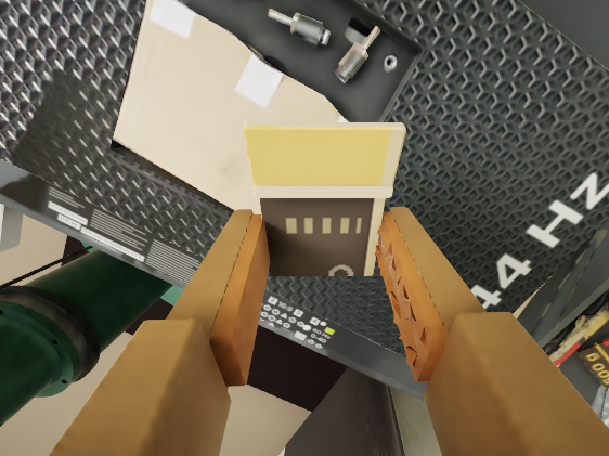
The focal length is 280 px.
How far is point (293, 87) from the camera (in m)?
0.131
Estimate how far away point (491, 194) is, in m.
0.150
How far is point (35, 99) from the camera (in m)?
0.142
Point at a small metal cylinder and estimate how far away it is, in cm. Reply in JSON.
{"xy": [302, 31], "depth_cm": 12.7}
